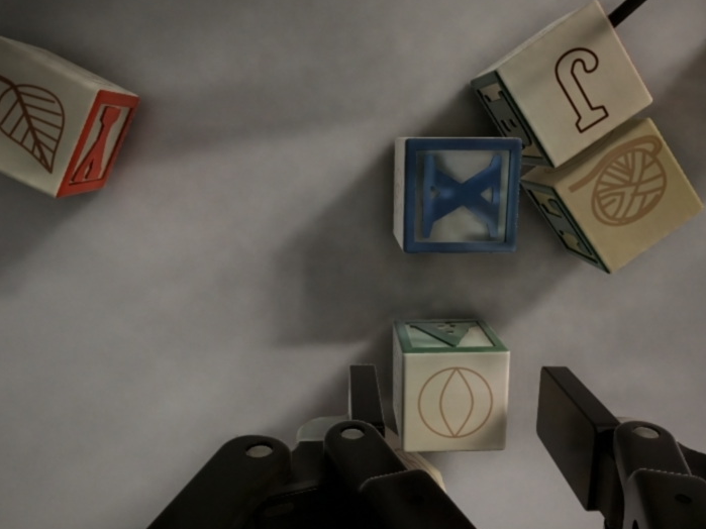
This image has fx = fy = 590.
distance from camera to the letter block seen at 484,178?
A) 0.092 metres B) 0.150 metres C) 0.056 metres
B
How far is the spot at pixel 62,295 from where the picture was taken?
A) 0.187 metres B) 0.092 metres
A
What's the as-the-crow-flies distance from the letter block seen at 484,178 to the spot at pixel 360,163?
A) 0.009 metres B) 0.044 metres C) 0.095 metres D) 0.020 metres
B
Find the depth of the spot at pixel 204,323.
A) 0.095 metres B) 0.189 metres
B
